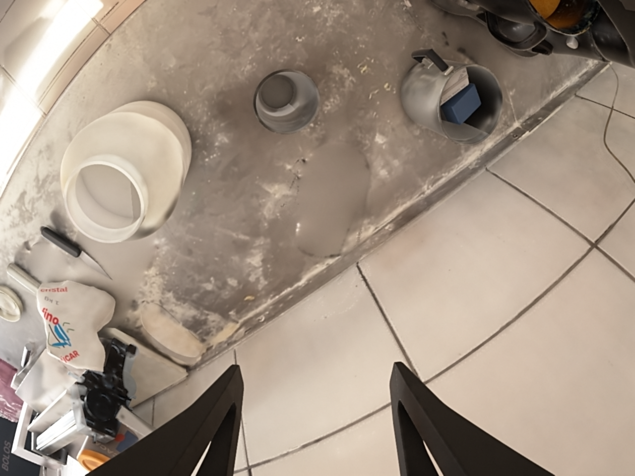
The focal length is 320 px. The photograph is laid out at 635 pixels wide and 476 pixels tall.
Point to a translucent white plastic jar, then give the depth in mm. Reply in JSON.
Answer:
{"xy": [103, 201], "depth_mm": 361}

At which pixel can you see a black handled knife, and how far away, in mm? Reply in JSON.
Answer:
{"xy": [51, 238], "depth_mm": 432}

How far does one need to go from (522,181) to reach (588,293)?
24.9cm

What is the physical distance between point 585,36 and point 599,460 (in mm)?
554

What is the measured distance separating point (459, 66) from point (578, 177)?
0.288 meters

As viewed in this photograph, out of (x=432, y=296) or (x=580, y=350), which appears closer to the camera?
(x=580, y=350)

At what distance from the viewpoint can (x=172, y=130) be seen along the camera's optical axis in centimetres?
34.2

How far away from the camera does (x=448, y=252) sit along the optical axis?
50.0 cm

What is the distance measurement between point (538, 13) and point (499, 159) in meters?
0.359

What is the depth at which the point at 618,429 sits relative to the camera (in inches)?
7.44

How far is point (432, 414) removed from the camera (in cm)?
7.4

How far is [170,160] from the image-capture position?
0.307m

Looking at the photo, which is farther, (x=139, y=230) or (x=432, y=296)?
(x=432, y=296)

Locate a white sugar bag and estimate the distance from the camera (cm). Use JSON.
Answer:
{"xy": [73, 321], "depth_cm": 44.0}

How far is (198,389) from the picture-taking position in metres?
0.637

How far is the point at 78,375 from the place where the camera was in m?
0.592

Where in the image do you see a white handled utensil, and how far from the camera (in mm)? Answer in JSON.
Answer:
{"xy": [22, 275], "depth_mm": 447}

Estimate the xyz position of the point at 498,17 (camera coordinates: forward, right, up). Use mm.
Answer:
(390, 310, 376)

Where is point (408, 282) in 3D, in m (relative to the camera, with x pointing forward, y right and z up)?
(0.513, 0.151, -0.074)

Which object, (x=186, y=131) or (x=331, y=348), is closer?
(x=186, y=131)

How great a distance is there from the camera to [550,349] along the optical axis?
0.305 m
